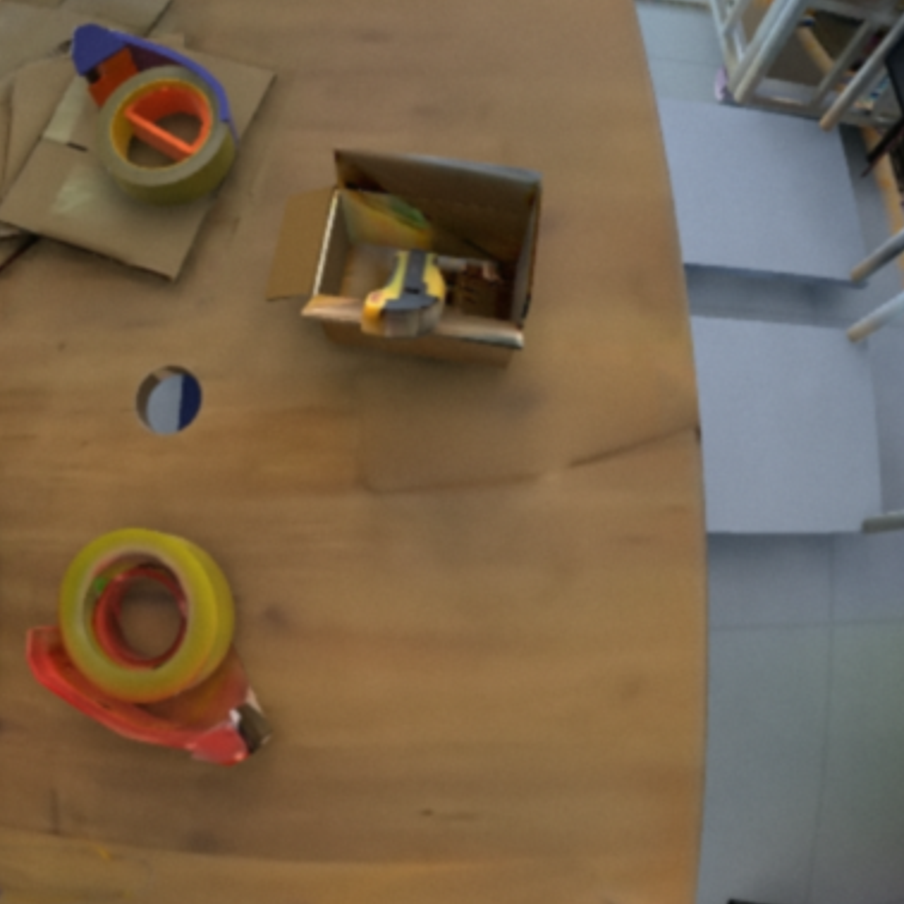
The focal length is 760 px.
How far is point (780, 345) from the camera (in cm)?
118.4
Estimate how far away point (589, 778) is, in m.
0.479
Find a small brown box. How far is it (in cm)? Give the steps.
Position in the image: (434, 197)
Opposite edges: (279, 233), (532, 271)
Size in the image = √((532 − 279)² + (271 − 233)²) = 256 px
Physical size ≈ 16.3 cm
Distance from the camera = focal length × physical size ÷ size in the image = 760 × 16.3 ÷ 256 = 48.4 cm
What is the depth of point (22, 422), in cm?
54.1
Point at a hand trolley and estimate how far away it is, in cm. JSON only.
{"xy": [814, 467], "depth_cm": 114.8}
